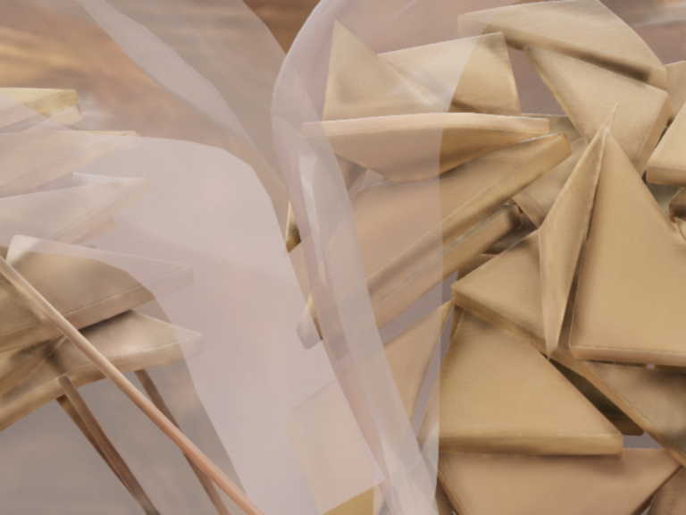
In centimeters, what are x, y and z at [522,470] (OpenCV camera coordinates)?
(3.8, 4.5, 49.9)

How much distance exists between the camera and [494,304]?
1.691 ft

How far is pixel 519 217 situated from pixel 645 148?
0.105 ft

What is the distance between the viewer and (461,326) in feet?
1.709

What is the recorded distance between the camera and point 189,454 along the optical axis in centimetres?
45.8

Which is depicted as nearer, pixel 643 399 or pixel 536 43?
pixel 643 399

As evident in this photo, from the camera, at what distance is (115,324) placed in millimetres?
522

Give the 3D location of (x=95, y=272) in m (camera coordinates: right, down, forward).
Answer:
(-0.054, 0.003, 0.515)

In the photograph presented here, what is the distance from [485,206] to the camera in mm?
520

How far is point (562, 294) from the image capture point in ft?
1.628

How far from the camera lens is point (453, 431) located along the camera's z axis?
49.9cm

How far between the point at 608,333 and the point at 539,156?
0.049m

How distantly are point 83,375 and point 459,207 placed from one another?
0.091m

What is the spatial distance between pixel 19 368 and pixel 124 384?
5.5 centimetres

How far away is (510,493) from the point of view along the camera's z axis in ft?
1.631

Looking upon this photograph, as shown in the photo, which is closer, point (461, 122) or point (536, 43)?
point (461, 122)
